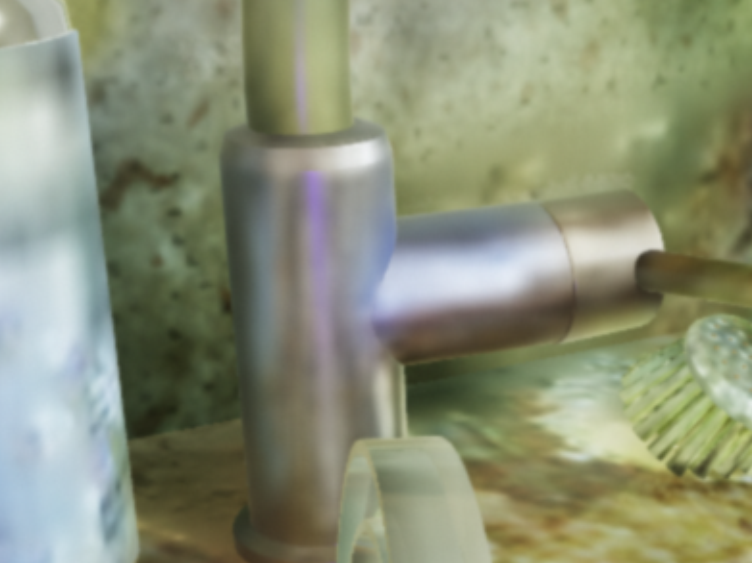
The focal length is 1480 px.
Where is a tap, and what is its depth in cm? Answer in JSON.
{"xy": [535, 268], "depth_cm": 37.1}
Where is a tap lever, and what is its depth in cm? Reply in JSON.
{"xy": [722, 289], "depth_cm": 37.2}
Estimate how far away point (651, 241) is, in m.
0.385
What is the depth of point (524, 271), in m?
0.370
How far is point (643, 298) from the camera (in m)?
0.388
